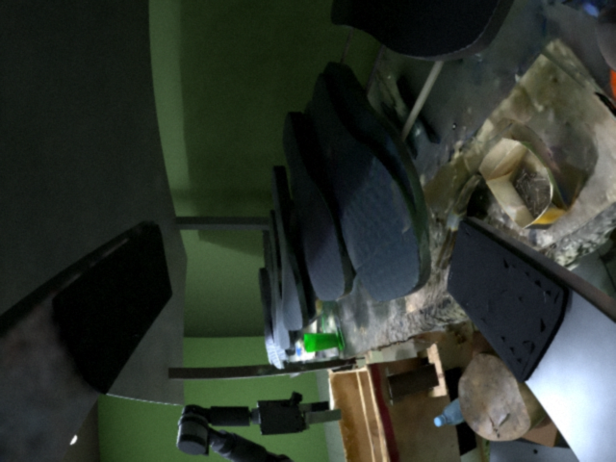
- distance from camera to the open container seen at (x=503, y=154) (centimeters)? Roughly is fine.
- 26 centimeters.
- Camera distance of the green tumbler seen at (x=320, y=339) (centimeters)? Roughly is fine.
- 92 centimeters.
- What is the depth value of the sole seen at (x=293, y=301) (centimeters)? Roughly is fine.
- 34 centimeters.
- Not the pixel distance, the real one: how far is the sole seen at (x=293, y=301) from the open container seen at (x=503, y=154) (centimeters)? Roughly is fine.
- 30 centimeters.
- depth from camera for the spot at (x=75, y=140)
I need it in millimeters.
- 304 millimeters.
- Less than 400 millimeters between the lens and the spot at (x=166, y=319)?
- No.
